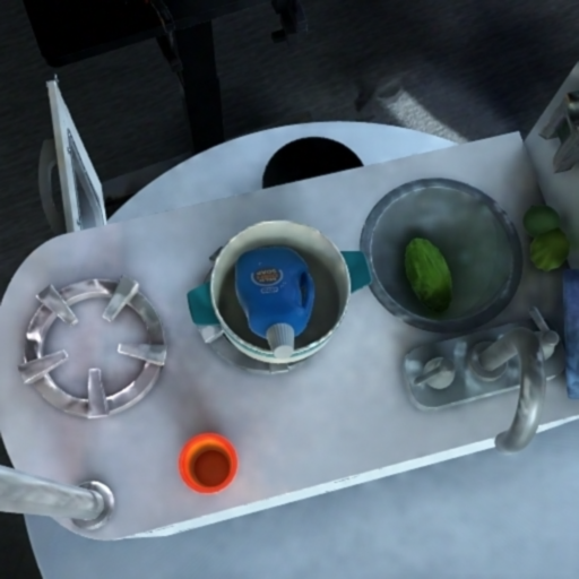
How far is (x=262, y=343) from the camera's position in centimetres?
73.8

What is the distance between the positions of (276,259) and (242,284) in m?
0.04

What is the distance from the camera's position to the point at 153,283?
78.1 centimetres

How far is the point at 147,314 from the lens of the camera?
759mm

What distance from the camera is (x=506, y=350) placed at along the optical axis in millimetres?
668

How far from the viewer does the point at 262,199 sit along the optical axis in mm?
811

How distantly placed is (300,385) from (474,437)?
6.77 inches

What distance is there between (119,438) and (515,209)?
1.502ft

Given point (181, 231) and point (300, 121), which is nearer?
point (181, 231)

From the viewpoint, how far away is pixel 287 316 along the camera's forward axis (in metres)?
0.67

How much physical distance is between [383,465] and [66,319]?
327 millimetres

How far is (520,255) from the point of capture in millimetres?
801

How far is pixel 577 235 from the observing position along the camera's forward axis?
77.2cm

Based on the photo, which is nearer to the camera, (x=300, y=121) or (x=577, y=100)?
(x=577, y=100)

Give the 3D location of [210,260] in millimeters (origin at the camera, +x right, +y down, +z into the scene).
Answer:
(-76, -28, 766)

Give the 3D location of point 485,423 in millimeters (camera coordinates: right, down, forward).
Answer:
(187, 128, 752)

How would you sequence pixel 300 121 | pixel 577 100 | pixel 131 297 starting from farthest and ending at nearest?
pixel 300 121
pixel 131 297
pixel 577 100

